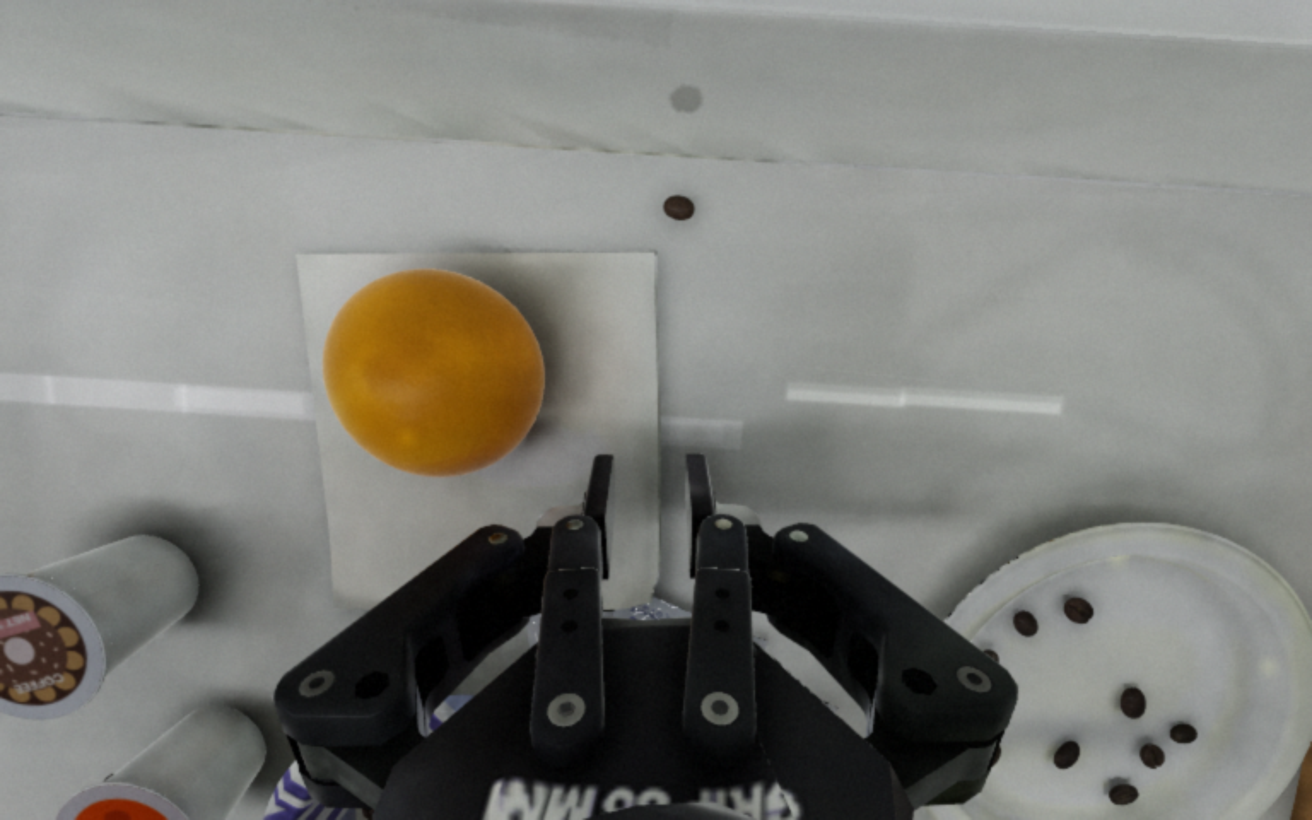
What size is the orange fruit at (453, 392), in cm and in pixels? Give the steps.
True span ≈ 6.2 cm
Opposite edges: (354, 293), (511, 450)
Apparent span = √((511 - 354)² + (450 - 293)²) = 222 px
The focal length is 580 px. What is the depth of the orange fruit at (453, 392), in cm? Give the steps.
Depth = focal length · true span / apparent span = 580 · 6.2 / 222 = 16.2 cm
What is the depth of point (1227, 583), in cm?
20.7
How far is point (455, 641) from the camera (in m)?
0.130
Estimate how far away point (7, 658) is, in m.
0.180
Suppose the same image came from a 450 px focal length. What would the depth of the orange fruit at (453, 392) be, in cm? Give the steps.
Depth = focal length · true span / apparent span = 450 · 6.2 / 222 = 12.6 cm
